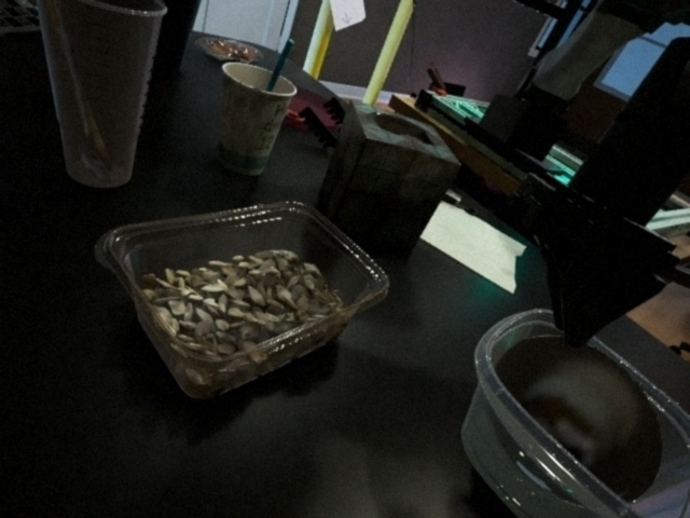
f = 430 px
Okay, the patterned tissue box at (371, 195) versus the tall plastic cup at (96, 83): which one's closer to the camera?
The tall plastic cup.
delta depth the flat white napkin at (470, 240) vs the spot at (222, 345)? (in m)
~0.329 m.
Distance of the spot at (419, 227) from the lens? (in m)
~0.500 m.
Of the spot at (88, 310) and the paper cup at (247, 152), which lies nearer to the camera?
The spot at (88, 310).
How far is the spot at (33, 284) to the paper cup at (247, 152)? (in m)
~0.281 m.
